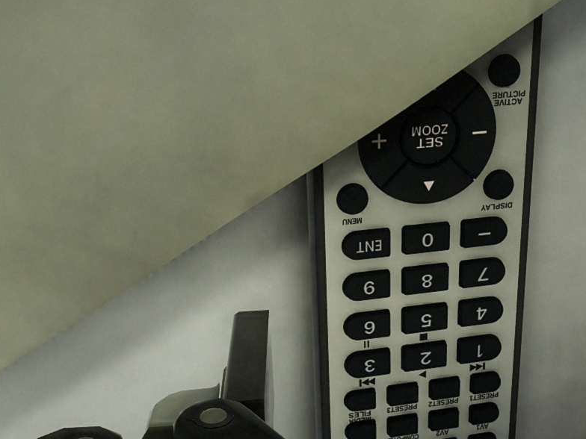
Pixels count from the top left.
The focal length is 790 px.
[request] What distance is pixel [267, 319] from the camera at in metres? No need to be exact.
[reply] Approx. 0.15 m
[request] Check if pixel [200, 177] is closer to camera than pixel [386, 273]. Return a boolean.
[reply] True
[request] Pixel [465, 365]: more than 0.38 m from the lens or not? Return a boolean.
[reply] False
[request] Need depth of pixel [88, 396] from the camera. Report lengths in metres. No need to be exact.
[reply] Approx. 0.19 m
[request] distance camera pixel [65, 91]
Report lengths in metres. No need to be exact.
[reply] Approx. 0.13 m
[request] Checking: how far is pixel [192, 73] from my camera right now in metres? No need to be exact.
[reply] Approx. 0.13 m
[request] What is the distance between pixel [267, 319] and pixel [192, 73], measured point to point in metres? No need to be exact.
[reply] Approx. 0.05 m
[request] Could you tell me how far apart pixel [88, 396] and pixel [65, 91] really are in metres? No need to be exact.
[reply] Approx. 0.09 m
